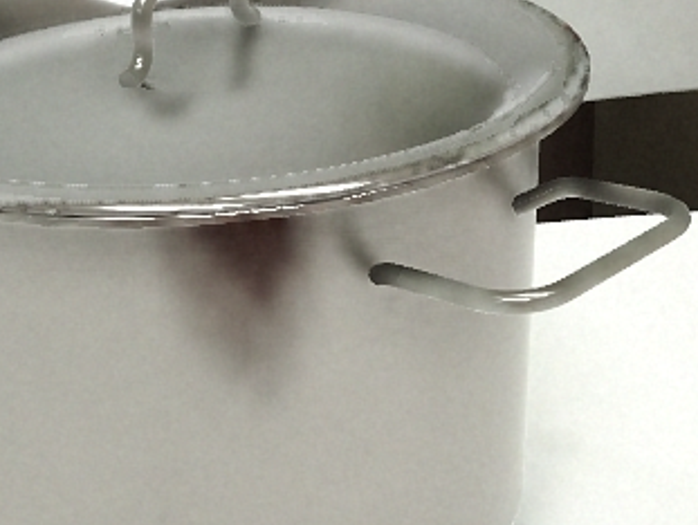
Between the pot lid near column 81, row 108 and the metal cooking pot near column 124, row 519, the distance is 4.8 centimeters.
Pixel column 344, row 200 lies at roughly 13.5 centimeters from the camera.
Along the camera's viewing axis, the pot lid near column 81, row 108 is 16.0 centimeters out.
